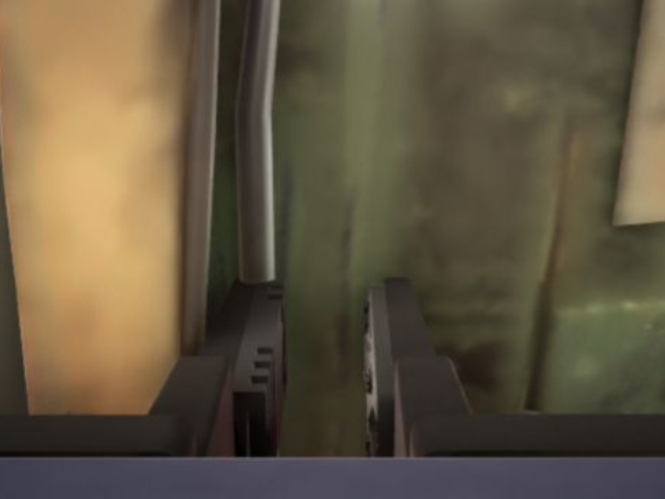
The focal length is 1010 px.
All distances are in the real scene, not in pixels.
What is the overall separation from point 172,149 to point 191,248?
0.047 feet

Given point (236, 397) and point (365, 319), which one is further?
point (365, 319)

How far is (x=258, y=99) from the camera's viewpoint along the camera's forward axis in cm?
13.6

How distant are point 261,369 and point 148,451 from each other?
4.0cm

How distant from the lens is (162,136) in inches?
4.50

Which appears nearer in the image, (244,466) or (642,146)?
(244,466)

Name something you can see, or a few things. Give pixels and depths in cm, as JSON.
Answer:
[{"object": "thin metal rod", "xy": [251, 265], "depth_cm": 14.4}]

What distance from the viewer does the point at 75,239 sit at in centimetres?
11.8

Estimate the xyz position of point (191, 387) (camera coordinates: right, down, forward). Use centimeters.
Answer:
(-1.4, 1.4, 10.2)

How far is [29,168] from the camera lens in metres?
0.12

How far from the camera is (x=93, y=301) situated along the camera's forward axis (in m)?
0.12

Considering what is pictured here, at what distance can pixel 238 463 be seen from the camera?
67 millimetres

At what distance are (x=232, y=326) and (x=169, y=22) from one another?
4.0 centimetres

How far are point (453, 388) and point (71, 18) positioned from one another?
0.06 meters

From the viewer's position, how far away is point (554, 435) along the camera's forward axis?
80mm

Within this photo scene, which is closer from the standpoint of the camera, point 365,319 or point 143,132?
point 143,132

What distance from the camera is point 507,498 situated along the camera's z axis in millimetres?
63

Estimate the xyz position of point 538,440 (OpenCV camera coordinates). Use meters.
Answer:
(0.016, 0.015, 0.079)
